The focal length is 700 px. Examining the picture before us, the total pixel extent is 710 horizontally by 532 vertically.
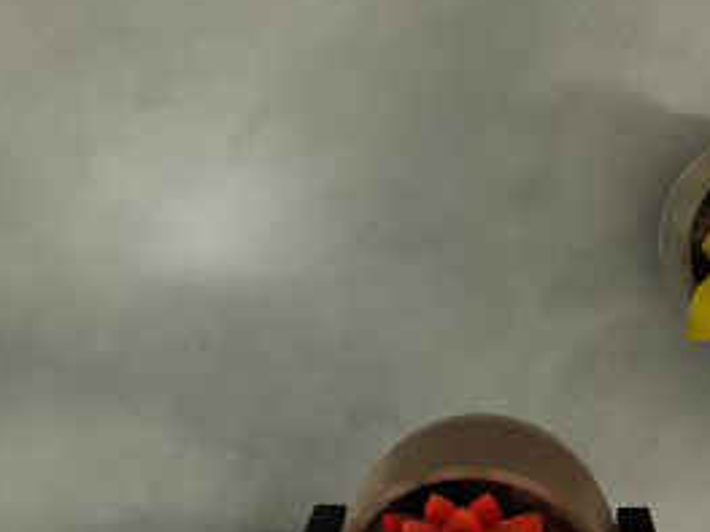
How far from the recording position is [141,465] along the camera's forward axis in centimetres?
27.4

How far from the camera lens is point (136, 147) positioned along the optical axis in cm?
25.3

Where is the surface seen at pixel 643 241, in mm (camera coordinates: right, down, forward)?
(93, -7, 206)

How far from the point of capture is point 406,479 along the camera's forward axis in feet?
0.448

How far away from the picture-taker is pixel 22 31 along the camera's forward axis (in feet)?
0.847

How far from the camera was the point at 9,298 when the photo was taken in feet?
0.910

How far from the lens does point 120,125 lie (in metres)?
0.254

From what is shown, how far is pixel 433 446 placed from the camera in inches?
5.64

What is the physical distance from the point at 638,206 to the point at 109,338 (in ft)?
0.612

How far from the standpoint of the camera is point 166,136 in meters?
0.249

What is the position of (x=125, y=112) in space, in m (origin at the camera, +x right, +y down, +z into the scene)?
(-0.069, -0.050, 0.252)

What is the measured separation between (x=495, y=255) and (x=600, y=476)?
0.273 feet

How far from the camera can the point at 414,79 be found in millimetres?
221

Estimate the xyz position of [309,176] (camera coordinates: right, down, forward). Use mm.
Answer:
(-11, -29, 237)
